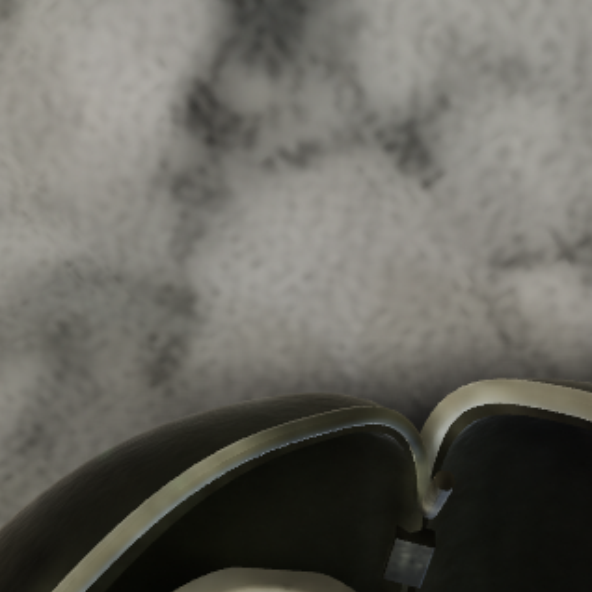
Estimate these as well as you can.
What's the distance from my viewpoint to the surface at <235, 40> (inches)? 3 in.
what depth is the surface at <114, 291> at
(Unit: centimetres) 10 cm.
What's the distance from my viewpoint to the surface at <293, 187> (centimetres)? 9 cm.
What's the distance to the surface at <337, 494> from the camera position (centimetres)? 9 cm.
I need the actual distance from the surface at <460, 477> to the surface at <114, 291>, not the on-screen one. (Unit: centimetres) 5 cm.
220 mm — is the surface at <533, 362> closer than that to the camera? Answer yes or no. Yes.
